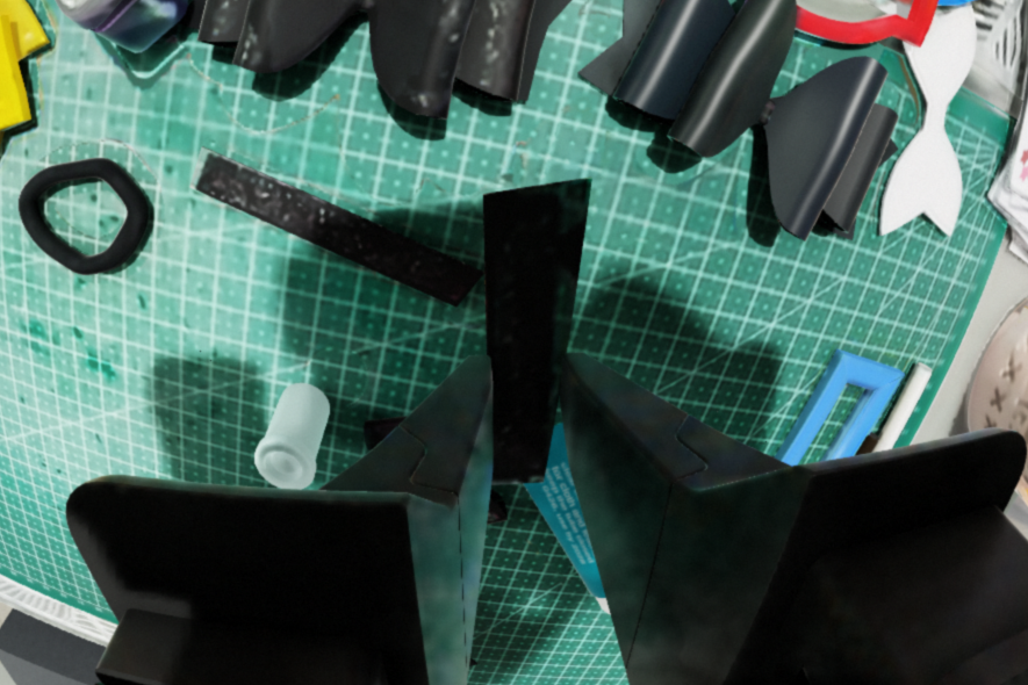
### Of the long black glitter strip seen at (274, 202) and the short black glitter strip seen at (531, 307), which sits deeper in the scene?
The long black glitter strip is further.

### Tell me how long the long black glitter strip seen at (274, 202) is, end to end. Roughly is fine.
Looks like 3 inches.

### How much is the distance from the short black glitter strip seen at (531, 307) to the long black glitter strip seen at (274, 202)? Roughly is fine.
~3 inches

